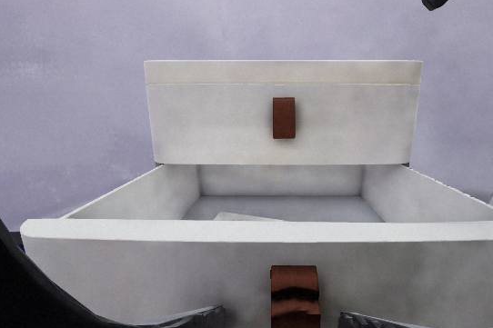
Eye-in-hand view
how much do i slide the jaws over and up or down so they're lined up on point <386, 135>
[centimeters]
Answer:
Right: 10.3 centimeters; up: 7.0 centimeters.
What vertical jog, in the tool frame, puts the fingertips in line with point <299, 134>? [centimeters]
Answer:
Up: 7.1 centimeters.
my fingertips and point <216, 130>: how far apart? [centimeters]
Answer:
13.8 centimeters.
